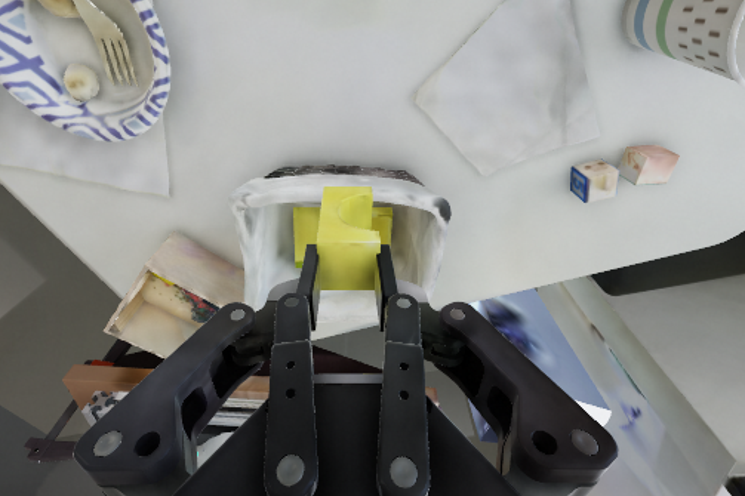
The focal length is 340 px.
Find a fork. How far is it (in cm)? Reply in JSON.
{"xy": [95, 15], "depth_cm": 25.9}
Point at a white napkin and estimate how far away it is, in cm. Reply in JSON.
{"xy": [530, 67], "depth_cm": 28.6}
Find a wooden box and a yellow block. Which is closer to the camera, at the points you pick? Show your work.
Wooden box: at (148, 298), depth ≈ 44.6 cm
Yellow block: at (342, 222), depth ≈ 16.8 cm
Depths: 16.8 < 44.6
Answer: yellow block
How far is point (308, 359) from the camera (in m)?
0.10
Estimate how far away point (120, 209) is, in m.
0.38
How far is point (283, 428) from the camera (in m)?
0.08
